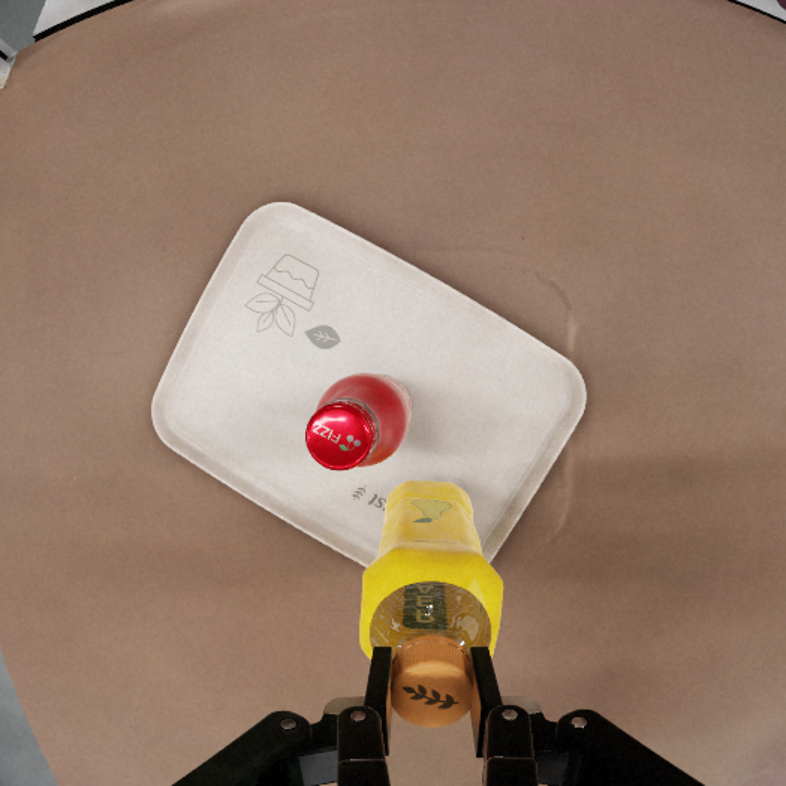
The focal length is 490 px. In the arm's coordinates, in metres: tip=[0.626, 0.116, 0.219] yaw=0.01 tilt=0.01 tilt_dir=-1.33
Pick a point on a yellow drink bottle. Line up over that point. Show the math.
Yellow drink bottle: at (460, 605)
Going straight down, the gripper lands at: (426, 516)
Error right in the image ≈ 0.011 m
Error up in the image ≈ 0.017 m (measured in the arm's xy plane; from this camera angle, the point appears below the landing spot)
Image right, in the arm's axes = (cos(yaw), sin(yaw)) = (cos(0.01), sin(0.01)) = (1.000, 0.010)
Image up, in the arm's axes = (-sin(yaw), cos(yaw)) = (-0.010, 1.000)
Move = error right × image right + error up × image up = 0.011 × (1.000, 0.010) + 0.017 × (-0.010, 1.000) = (0.011, 0.017) m
New position = tip + move = (0.626, 0.116) + (0.011, 0.017) = (0.637, 0.133) m
Distance to move = √(0.011² + 0.017²) = 0.02025 m
Lined up before the move (within 0.02 m)? 0.02025 ≥ 0.02, so no
